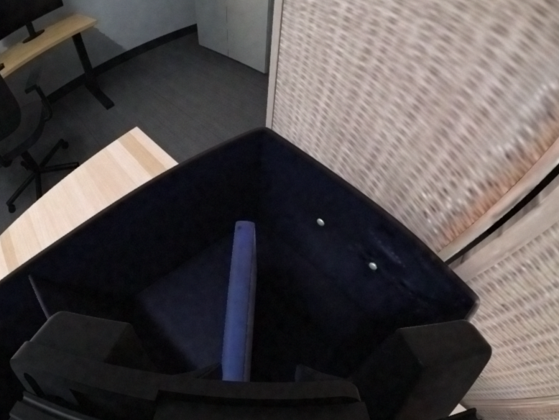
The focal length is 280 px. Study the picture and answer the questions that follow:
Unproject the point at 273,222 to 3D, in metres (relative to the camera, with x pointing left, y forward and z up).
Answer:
(0.009, 0.413, -0.019)

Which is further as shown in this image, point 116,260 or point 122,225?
point 116,260

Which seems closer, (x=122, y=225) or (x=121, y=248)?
(x=122, y=225)

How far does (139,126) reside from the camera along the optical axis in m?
1.683

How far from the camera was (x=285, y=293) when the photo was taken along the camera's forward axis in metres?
0.385

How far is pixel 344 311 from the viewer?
37.7cm

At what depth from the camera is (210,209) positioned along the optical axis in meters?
0.346

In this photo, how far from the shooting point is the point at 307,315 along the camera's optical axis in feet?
1.212

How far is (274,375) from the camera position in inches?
12.62

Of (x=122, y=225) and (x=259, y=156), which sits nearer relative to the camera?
(x=122, y=225)

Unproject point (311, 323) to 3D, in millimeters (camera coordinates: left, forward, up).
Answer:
(-46, 363, -157)

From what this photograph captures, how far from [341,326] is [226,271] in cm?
18.4

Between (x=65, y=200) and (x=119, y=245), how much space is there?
1.073 feet

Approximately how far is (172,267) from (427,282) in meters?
0.330

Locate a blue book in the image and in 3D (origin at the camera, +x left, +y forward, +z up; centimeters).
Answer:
(246, 238), at (3.2, 26.7, -2.7)

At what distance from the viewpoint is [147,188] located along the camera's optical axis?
9.69 inches

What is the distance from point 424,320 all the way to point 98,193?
1.909ft

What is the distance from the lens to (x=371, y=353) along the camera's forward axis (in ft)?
1.130
